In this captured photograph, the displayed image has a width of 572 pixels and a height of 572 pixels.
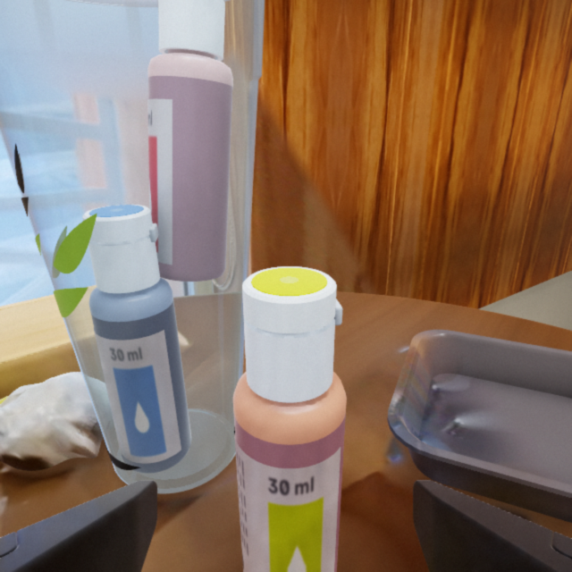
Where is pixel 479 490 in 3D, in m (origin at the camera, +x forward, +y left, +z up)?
(0.168, -0.075, -0.080)

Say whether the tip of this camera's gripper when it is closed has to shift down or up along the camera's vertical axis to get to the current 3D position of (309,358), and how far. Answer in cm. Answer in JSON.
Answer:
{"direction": "up", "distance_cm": 3.5}

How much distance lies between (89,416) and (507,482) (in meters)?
0.169

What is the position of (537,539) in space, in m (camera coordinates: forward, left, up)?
(0.066, -0.038, -0.039)

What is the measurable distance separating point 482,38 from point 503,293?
64.3cm

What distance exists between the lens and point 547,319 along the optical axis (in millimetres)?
1405

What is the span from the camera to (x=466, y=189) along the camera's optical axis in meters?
0.929

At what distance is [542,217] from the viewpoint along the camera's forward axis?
3.810 ft

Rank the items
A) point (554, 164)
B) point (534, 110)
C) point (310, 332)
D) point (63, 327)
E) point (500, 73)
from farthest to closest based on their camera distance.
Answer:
1. point (554, 164)
2. point (534, 110)
3. point (500, 73)
4. point (63, 327)
5. point (310, 332)

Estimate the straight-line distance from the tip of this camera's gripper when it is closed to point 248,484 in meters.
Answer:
0.012

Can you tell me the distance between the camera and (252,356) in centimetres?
10.0

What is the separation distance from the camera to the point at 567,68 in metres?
1.006

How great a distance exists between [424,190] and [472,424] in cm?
72.1

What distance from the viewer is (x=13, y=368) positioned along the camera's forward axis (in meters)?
0.209

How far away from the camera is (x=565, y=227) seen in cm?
125.9

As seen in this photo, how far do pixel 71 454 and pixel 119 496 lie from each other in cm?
11.4

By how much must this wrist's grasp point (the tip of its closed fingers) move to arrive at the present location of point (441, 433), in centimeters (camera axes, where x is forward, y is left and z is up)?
(9.7, -7.2, -1.6)

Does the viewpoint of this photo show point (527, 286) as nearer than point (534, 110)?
No

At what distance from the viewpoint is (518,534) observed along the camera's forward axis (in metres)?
0.068

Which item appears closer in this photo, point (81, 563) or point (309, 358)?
point (81, 563)

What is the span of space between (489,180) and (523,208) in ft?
0.631

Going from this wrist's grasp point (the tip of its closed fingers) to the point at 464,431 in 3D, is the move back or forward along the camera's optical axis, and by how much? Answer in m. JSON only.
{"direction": "forward", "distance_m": 0.098}

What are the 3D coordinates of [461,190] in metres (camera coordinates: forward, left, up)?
(0.922, -0.376, 0.204)

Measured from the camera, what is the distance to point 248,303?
0.095 m

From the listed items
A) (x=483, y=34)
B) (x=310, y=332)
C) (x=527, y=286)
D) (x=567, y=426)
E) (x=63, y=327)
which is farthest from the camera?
(x=527, y=286)

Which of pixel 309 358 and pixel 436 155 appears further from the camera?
pixel 436 155

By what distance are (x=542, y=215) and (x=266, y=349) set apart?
4.228 ft
